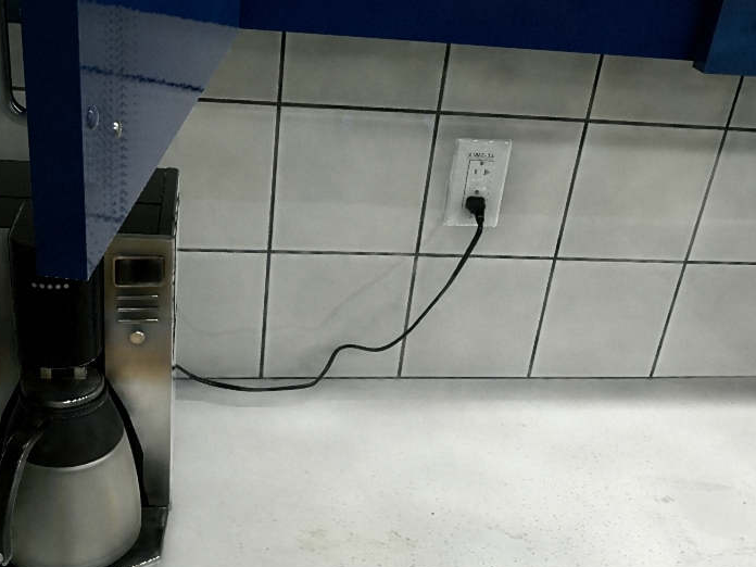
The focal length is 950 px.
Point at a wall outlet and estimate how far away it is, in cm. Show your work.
Location: (471, 165)
Endpoints: (449, 177), (503, 186)
Size in the image = √((503 - 449)² + (186 - 177)²) = 55 px
Actual size ≈ 7.6 cm
Depth = focal length × actual size / size in the image = 950 × 7.6 / 55 = 131.3 cm
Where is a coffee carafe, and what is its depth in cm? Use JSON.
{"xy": [65, 526], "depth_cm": 94.8}
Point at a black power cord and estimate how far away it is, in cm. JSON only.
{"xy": [251, 390], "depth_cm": 126.4}
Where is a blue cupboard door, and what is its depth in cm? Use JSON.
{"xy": [122, 106], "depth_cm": 41.9}
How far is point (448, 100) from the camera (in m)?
1.195
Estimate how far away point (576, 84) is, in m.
1.214
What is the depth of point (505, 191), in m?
1.274
